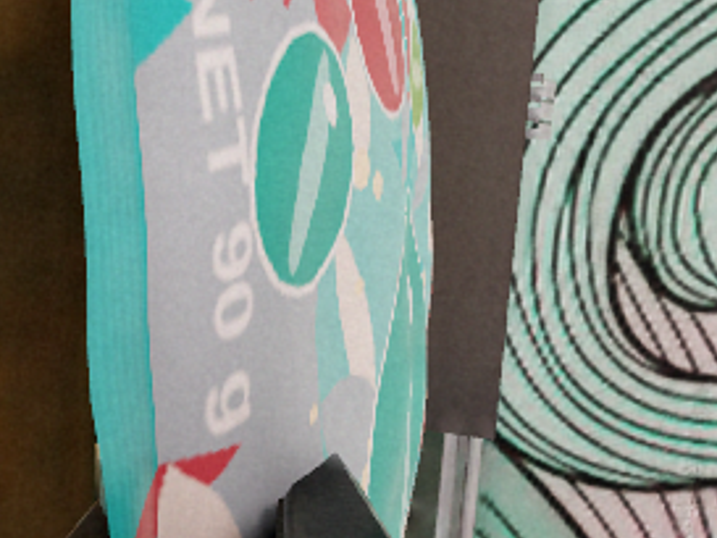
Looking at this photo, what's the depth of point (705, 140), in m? 0.492 m
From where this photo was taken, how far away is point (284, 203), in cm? 8.9 cm
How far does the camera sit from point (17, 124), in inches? 5.5 in
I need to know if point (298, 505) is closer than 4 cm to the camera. No
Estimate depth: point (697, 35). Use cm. 48.1 cm
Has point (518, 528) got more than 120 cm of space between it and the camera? No
